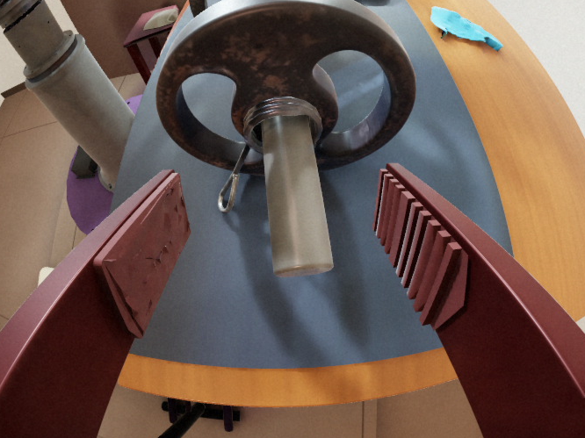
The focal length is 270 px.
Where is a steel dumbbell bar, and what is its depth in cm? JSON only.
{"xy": [299, 240], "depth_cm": 10.9}
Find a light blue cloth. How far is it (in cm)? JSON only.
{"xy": [459, 24], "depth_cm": 32.6}
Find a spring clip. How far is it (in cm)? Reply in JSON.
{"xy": [266, 108], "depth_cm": 12.8}
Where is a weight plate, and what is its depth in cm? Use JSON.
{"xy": [256, 58], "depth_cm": 10.6}
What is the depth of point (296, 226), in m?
0.11
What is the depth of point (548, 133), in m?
0.25
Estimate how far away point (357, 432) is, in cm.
66.9
